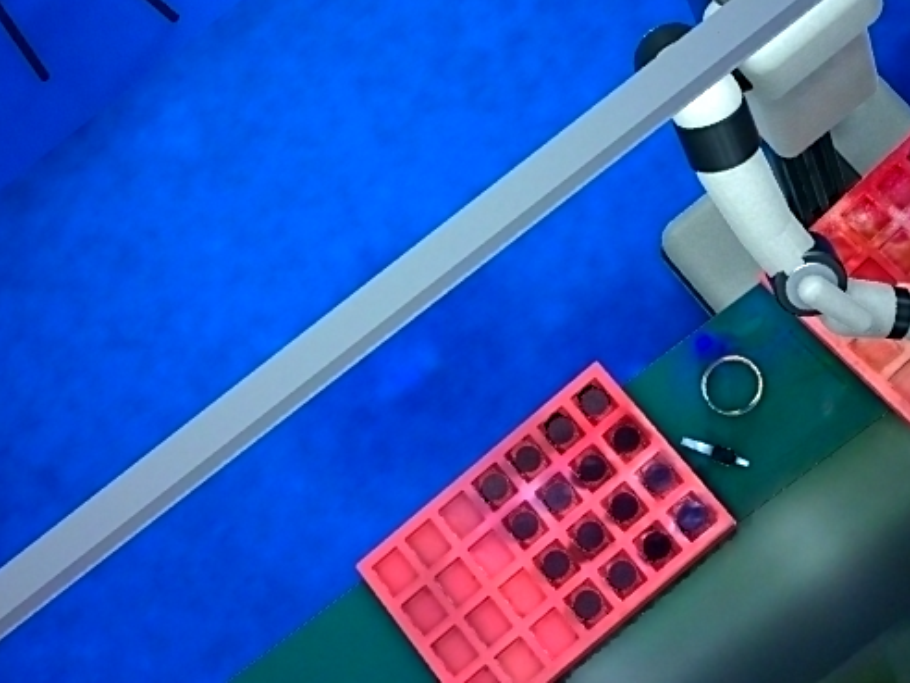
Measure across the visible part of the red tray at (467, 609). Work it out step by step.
Physical span ≈ 44.6 cm
Edges: (420, 653), (667, 442)
Apparent span = √((667 - 420)² + (653 - 442)²) = 325 px
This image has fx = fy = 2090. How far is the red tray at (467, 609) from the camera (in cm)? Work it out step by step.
Distance from the camera = focal length · physical span / apparent span = 2090 · 44.6 / 325 = 286.8 cm
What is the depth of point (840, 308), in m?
2.452
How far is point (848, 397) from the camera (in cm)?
282.8
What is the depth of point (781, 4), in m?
1.890
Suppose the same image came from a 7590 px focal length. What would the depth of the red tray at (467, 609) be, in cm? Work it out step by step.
Distance from the camera = focal length · physical span / apparent span = 7590 · 44.6 / 325 = 1041.6 cm
